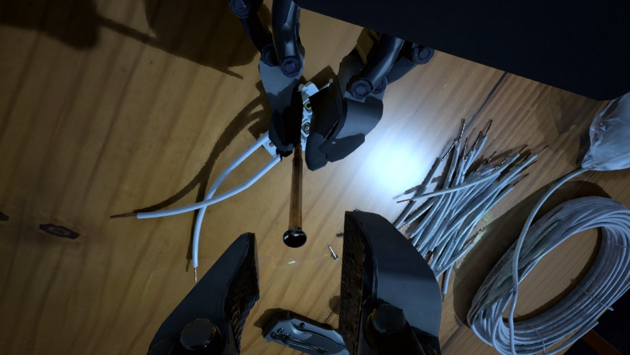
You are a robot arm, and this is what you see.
How far must the end effector move forward until its tips are level with the cut wire at <518, 167> in meters?
Answer: 0.190
teleop check: sideways distance from claw to the white wire at <259, 142> in meters? Use signs: + is left.
Answer: 0.033
how far do the fingers have to go forward to get to the spot at pixel <310, 186>
Give it in meters.
Answer: 0.140
Going 0.06 m along the direction the fingers point: short of the white wire at <259, 142> still?
Answer: yes
gripper has to go right for the spot at pixel <573, 192>?
Answer: yes
Give me the fingertip distance to the spot at pixel <199, 124>. Give it in meters.
Answer: 0.147
Quick check: fingertips to the spot at pixel <573, 192>, along the approach axis, how far in meters?
Answer: 0.222
With respect to the gripper, is the cut wire at <518, 167> located on the left or on the right?
Answer: right
